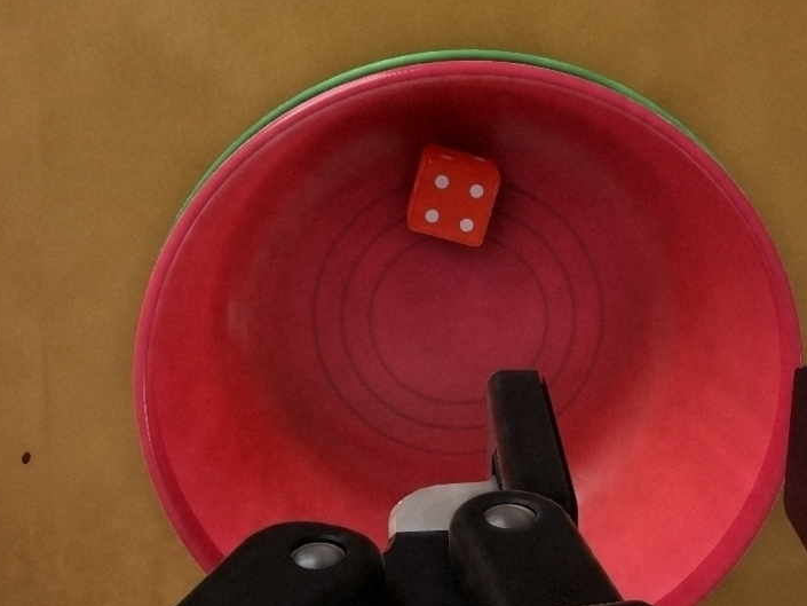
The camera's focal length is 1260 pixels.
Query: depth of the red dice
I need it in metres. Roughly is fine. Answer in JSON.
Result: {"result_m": 0.24}
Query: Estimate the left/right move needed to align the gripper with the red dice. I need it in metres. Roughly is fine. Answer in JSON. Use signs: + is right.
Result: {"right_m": -0.03}
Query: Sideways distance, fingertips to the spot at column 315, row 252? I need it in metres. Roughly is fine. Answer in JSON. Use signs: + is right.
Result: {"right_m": -0.05}
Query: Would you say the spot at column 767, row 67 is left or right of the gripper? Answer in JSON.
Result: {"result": "right"}
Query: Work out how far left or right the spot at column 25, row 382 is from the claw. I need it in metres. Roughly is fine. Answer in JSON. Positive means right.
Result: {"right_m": -0.12}
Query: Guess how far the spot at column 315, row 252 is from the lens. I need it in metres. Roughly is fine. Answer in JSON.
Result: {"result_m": 0.26}
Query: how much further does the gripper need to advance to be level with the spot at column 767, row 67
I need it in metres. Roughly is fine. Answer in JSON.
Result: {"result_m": 0.11}
